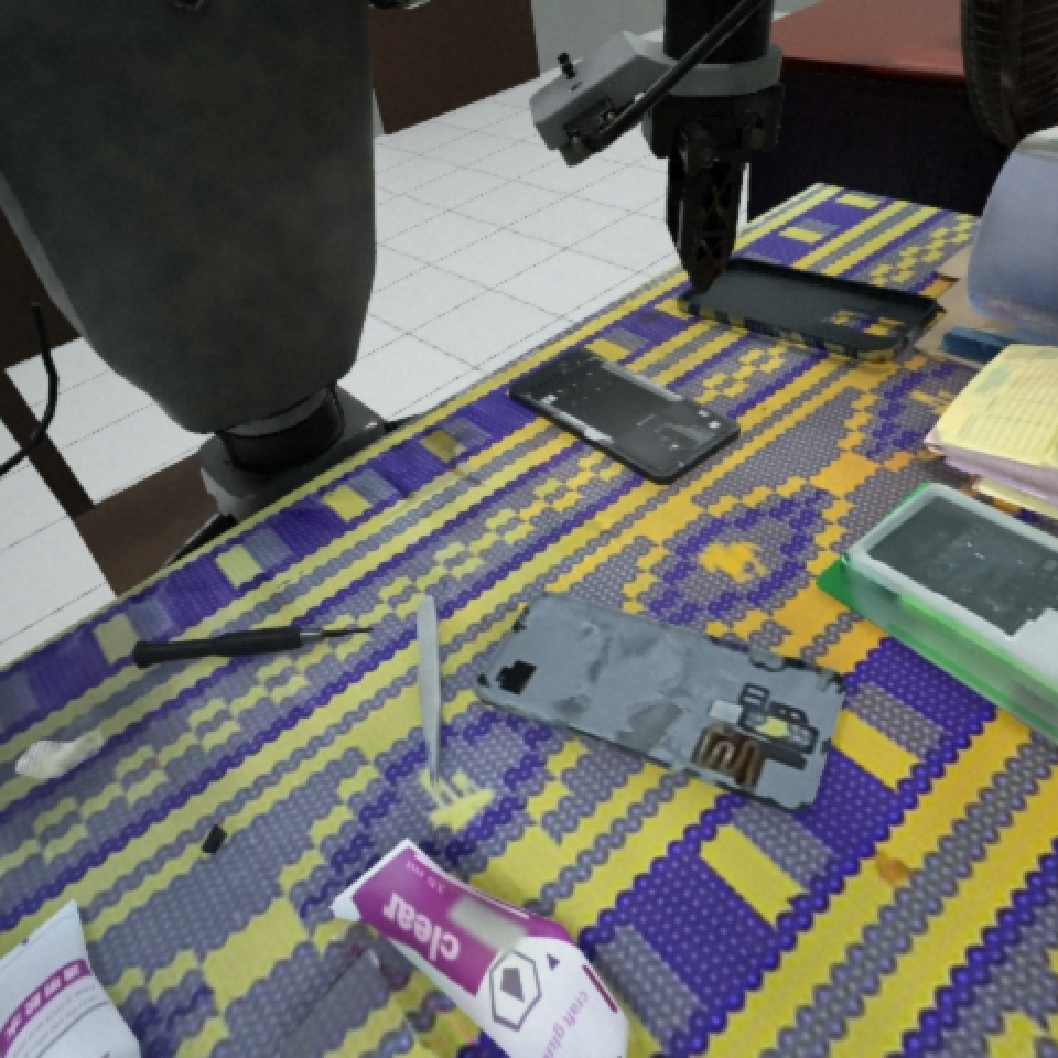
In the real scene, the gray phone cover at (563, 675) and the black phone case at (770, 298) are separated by 0.383 m, point to point.
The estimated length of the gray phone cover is 0.161 m.
